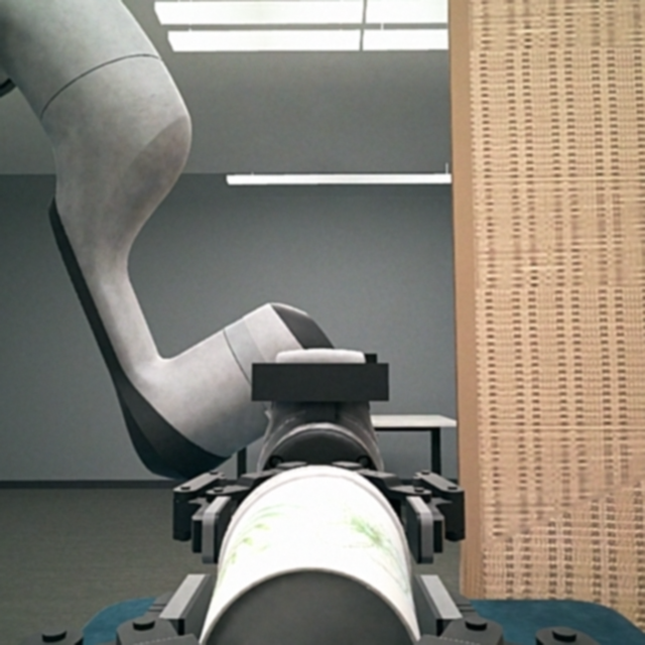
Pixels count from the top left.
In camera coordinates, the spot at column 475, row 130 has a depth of 0.968 metres.
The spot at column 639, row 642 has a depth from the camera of 0.724 metres.
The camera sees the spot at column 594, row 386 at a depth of 0.924 metres.
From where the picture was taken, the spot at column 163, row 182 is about 0.495 metres away.
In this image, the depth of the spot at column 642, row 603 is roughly 0.895 metres.
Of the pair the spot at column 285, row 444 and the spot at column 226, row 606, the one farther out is the spot at column 285, row 444.
